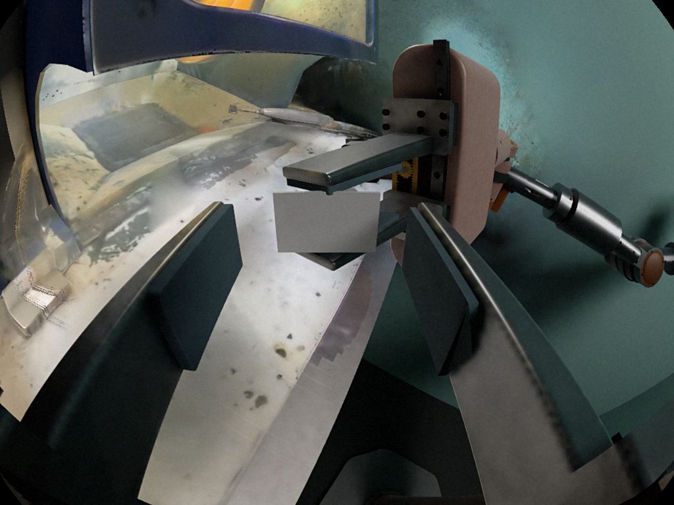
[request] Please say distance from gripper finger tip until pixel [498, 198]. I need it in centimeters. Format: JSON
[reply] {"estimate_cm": 32.1}
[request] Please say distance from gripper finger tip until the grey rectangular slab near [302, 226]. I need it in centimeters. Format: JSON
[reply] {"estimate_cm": 0.9}
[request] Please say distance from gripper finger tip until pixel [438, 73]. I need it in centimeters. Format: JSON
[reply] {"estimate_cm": 10.4}
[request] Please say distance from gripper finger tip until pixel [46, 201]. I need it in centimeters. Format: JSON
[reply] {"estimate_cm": 24.5}
